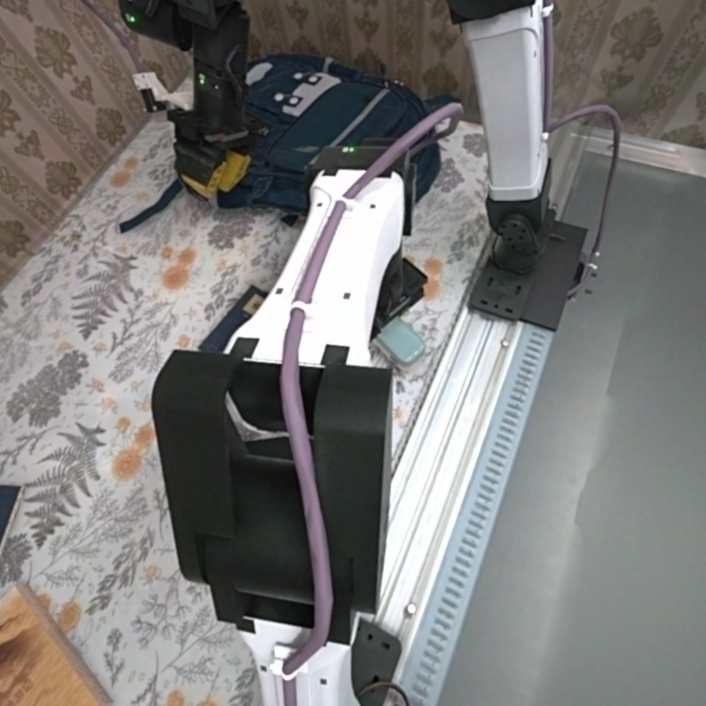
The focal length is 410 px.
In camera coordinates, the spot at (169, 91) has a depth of 87.3 centimeters.
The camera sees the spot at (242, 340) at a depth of 16.9 centimeters.
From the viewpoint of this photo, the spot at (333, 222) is 21.4 centimeters away.
